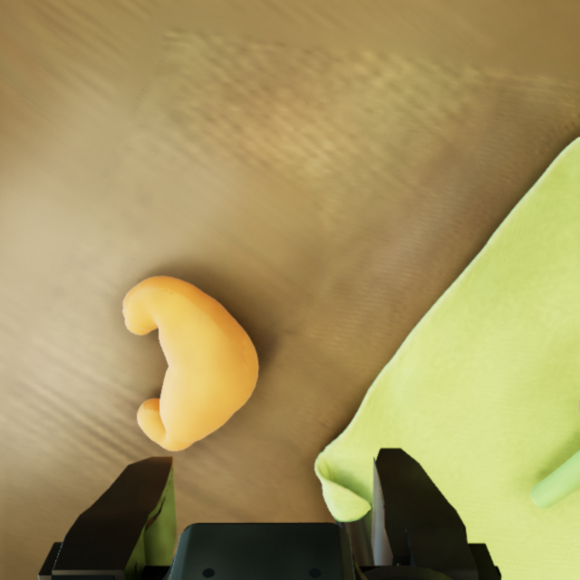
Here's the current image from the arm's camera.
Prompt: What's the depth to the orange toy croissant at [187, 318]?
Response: ~21.9 cm

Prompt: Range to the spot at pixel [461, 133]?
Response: ~21.8 cm

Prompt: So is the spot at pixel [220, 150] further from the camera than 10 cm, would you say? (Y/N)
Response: Y

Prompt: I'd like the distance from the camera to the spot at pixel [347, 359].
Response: ~24.5 cm

